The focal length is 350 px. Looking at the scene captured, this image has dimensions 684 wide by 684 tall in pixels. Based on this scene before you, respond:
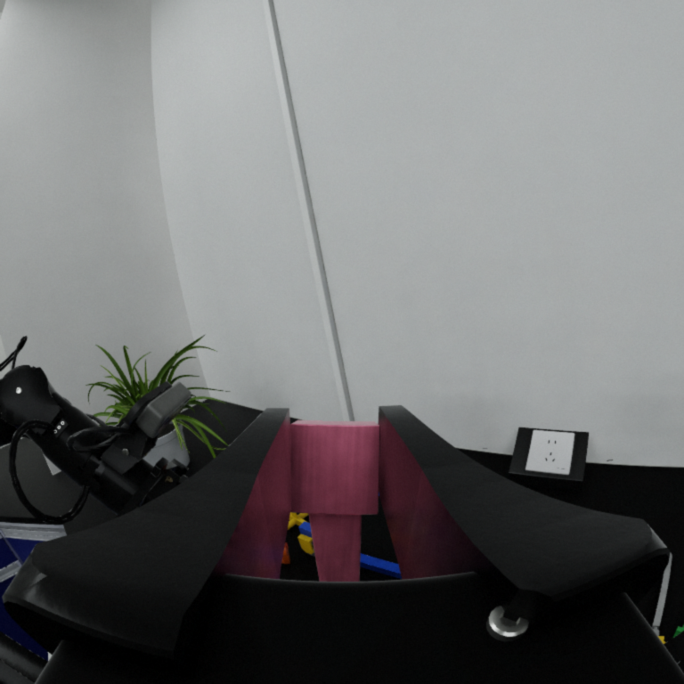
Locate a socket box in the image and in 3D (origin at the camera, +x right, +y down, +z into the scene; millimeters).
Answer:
[543, 465], at (368, 225, 542)

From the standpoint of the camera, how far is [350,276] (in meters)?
0.78

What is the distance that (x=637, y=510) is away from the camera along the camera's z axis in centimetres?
38.9

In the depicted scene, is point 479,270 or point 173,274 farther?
point 173,274

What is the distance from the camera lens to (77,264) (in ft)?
3.08

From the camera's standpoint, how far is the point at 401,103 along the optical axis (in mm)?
569

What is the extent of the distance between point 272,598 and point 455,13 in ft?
2.58

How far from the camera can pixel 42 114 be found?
0.73m

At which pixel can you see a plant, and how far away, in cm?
(163, 373), 79.5 cm

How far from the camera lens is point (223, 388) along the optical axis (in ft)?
4.23

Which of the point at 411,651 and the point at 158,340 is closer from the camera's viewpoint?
the point at 411,651

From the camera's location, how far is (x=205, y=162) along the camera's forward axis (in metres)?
0.97

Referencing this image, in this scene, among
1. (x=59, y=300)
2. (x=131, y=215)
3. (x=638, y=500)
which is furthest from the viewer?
(x=131, y=215)

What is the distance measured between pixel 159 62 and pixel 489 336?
1.59 meters

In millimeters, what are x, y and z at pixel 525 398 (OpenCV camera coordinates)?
(354, 109, 608)

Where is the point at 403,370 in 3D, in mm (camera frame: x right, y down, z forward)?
(135, 62, 766)

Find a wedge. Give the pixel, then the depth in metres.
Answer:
(352, 453), 0.086 metres

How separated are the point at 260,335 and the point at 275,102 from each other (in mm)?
665

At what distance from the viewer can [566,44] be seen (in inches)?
13.65

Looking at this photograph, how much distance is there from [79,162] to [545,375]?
152.3 cm
